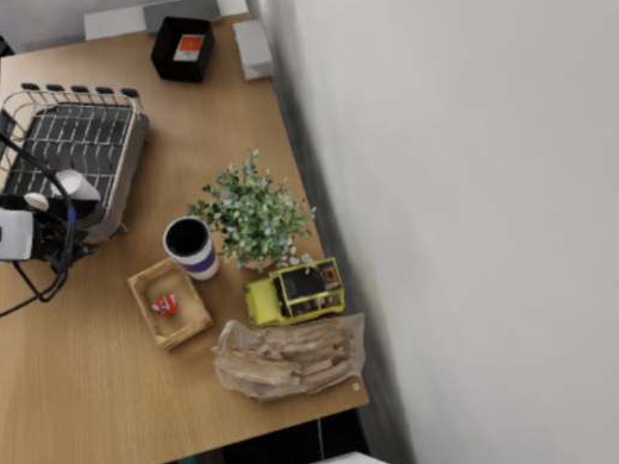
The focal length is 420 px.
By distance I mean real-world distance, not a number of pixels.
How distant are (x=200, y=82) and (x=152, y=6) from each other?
13.60 inches

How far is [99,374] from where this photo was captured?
836 millimetres

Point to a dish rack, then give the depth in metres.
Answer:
[104,131], 1.050 metres

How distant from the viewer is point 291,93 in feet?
4.170

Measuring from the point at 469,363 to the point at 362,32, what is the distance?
1.524 feet

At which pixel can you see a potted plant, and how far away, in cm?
(260, 237), 81.9 cm

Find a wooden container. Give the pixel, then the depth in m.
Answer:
[154,282], 0.916 m

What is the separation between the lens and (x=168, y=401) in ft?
2.690

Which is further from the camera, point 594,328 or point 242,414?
point 242,414

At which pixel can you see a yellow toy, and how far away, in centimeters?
(314,290), 80.3 centimeters

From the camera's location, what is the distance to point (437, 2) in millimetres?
397

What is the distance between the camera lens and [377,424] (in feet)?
3.840

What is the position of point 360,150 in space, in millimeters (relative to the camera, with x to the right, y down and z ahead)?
(88, -143, 737)

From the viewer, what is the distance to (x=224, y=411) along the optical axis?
2.679ft

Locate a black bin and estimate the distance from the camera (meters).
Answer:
(168, 29), 1.187 meters

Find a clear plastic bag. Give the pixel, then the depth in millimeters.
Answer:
(287, 352), 794 millimeters

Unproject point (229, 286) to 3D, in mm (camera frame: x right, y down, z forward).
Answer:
(-178, 120, 922)

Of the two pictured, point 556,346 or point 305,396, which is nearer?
point 556,346

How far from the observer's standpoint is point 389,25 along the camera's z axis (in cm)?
50.6

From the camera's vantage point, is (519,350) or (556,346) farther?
(519,350)

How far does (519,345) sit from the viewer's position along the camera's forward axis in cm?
40.1

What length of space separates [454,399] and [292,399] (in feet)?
1.151

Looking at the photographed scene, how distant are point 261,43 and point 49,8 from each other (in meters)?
0.654
